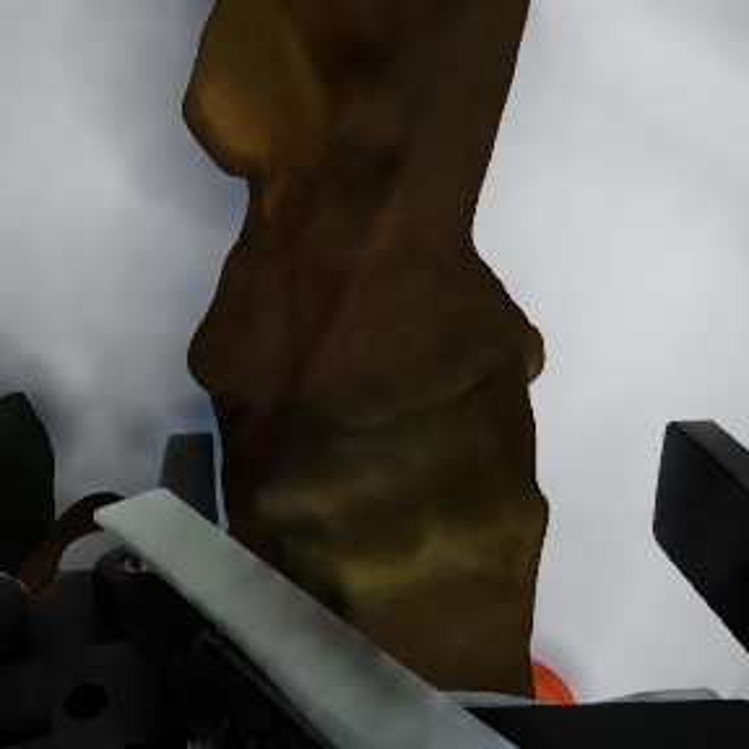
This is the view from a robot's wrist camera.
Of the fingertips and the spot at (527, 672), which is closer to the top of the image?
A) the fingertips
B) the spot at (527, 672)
A
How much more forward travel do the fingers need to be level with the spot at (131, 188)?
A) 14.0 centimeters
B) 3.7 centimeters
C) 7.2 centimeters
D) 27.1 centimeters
B
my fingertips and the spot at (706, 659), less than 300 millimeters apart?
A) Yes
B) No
A
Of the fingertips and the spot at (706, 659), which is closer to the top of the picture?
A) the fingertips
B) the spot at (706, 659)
A
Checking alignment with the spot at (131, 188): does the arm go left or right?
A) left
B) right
A
